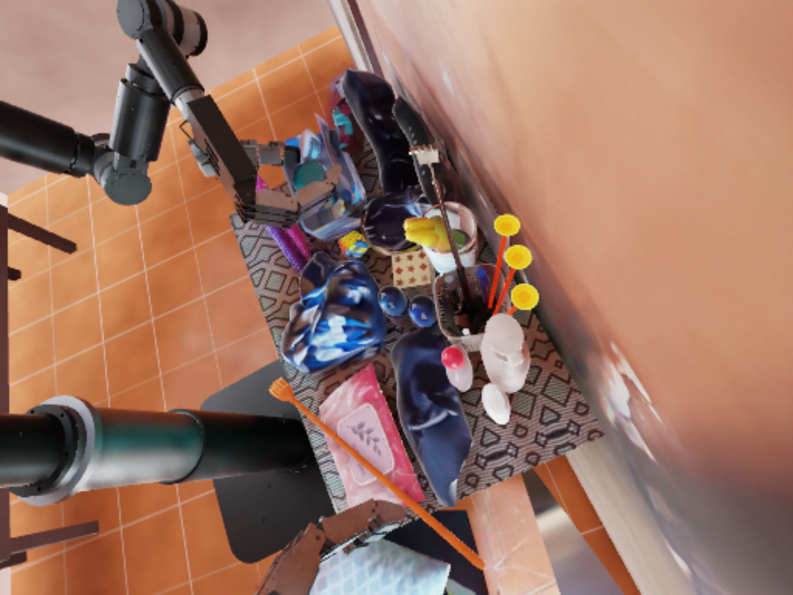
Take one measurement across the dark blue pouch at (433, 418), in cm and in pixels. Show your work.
Actual span ≈ 23.1 cm
Edges: (410, 332), (455, 500)
Apparent span = √((455 − 410)² + (500 − 332)²) = 174 px
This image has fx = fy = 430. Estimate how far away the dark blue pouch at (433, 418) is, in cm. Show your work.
Distance from the camera = focal length × actual span ÷ apparent span = 430 × 23.1 ÷ 174 = 57.1 cm
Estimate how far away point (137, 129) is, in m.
0.68
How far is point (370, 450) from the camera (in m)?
0.60
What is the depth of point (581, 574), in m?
0.31
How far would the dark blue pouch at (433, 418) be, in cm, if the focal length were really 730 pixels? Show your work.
Distance from the camera = focal length × actual span ÷ apparent span = 730 × 23.1 ÷ 174 = 96.9 cm
